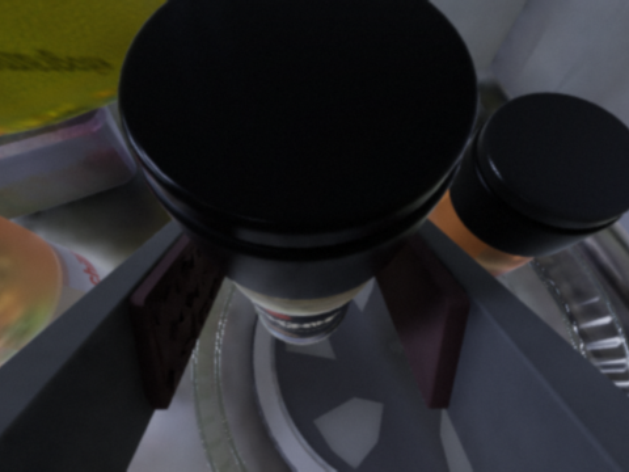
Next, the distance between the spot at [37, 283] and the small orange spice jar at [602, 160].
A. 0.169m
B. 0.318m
A. 0.169m
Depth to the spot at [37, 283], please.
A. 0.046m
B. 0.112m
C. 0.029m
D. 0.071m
B. 0.112m
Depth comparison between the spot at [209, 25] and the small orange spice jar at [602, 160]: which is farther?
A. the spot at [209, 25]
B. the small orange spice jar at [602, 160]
B. the small orange spice jar at [602, 160]
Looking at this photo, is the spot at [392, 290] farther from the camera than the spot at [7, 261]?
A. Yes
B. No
B. No
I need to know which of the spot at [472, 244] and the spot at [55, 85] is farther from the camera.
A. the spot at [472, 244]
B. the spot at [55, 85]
B. the spot at [55, 85]
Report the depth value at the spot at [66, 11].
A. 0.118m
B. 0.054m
A. 0.118m
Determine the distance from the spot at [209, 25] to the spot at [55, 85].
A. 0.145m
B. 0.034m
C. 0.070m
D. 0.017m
A. 0.145m
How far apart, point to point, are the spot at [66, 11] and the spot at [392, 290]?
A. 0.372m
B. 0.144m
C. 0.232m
B. 0.144m
